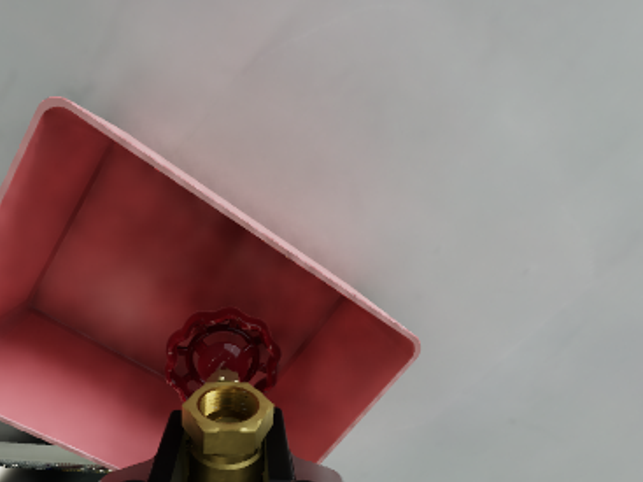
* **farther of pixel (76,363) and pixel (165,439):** pixel (76,363)
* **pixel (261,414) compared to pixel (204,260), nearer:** pixel (261,414)
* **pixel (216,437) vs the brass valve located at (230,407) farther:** the brass valve located at (230,407)
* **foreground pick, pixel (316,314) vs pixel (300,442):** pixel (300,442)
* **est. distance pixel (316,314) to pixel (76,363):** 0.12 meters
